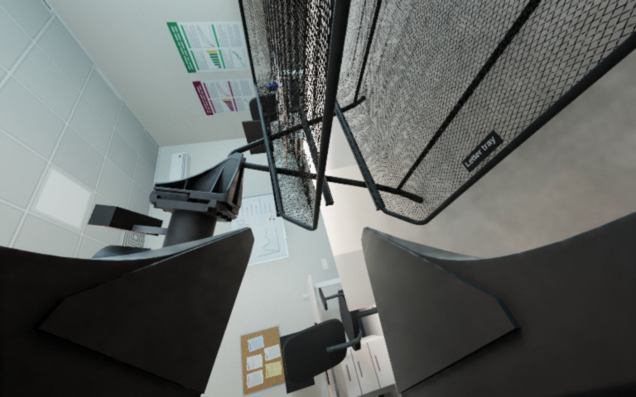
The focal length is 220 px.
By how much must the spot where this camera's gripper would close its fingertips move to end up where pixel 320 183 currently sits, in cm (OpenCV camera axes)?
(0.8, -3.2, 4.2)

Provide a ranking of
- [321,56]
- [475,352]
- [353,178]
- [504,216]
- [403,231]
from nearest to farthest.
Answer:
1. [475,352]
2. [321,56]
3. [504,216]
4. [403,231]
5. [353,178]

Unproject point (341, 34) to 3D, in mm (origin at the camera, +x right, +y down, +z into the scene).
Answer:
(9, -65, 86)

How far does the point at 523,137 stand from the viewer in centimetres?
14.6

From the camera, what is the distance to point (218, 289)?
0.283ft

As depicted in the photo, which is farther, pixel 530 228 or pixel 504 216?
pixel 504 216

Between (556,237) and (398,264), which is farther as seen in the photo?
(556,237)

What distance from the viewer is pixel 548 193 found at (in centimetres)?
17.6

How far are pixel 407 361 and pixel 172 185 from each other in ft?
1.092

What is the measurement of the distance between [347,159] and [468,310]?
0.599m

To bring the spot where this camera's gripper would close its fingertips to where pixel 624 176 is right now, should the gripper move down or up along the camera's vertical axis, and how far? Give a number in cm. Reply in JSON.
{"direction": "up", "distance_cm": 3.4}

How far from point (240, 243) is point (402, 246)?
7.5cm

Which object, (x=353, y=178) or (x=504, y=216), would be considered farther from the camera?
(x=353, y=178)

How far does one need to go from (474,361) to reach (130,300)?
0.072 metres

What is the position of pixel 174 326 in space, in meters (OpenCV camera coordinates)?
(-0.041, 0.036, 0.062)

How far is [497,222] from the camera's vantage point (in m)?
0.222

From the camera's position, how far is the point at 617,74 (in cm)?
13.3

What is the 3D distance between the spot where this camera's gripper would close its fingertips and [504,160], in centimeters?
20.7

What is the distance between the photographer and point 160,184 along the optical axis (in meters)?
0.291

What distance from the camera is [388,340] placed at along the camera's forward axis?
0.285 ft

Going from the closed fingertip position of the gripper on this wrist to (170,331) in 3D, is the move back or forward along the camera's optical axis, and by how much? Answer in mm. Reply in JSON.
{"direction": "back", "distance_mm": 67}

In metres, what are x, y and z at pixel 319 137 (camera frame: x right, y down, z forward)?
(0.001, -0.042, 0.148)

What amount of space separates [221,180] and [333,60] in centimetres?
26.6

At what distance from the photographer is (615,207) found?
0.143 meters

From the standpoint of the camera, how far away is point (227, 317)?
96 mm

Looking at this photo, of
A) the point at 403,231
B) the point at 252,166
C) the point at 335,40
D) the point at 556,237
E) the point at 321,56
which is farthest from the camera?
the point at 403,231

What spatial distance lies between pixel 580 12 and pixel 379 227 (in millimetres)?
398
